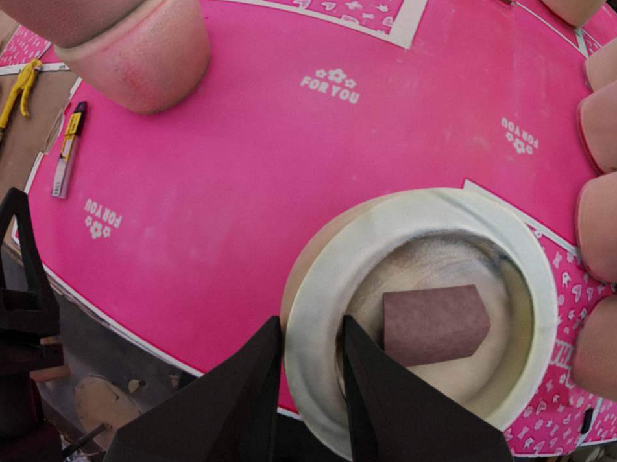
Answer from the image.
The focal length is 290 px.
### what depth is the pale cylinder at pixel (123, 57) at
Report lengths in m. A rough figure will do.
0.16 meters or so.

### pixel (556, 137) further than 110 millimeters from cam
Yes

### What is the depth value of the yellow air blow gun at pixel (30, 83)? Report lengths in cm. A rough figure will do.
It's 27 centimeters away.

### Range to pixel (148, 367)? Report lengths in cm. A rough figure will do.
87 centimeters, roughly.

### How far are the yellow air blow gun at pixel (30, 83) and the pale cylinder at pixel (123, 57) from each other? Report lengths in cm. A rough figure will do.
roughly 35 centimeters

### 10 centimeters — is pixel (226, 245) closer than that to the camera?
No

